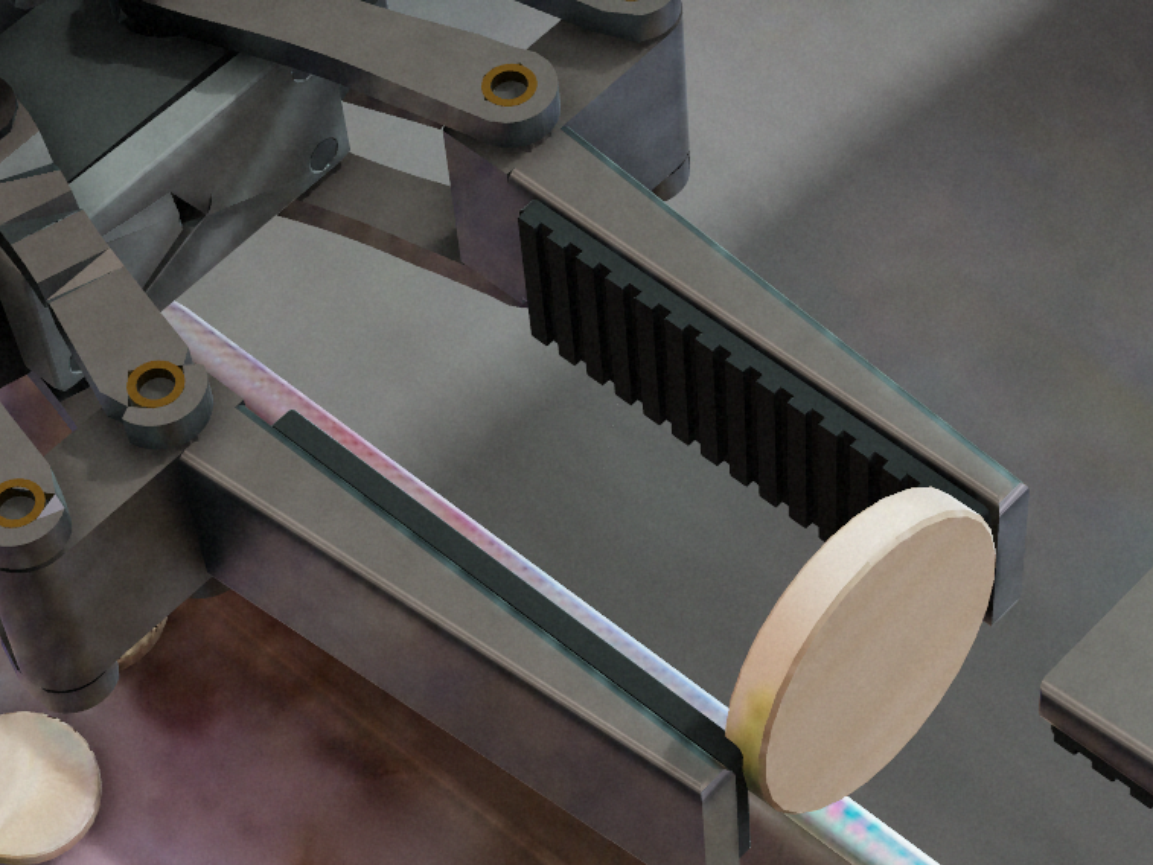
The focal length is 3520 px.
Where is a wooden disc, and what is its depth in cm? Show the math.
Pixel: (911, 619)
Endpoints: (760, 798), (958, 501)
Size in the image = √((958 − 760)² + (798 − 501)²) = 357 px
True size ≈ 3.4 cm
Distance from the camera = focal length × true size / size in the image = 3520 × 3.4 / 357 = 33.5 cm
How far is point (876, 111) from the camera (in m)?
1.46
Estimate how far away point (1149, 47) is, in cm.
145.7
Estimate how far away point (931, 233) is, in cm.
143.8
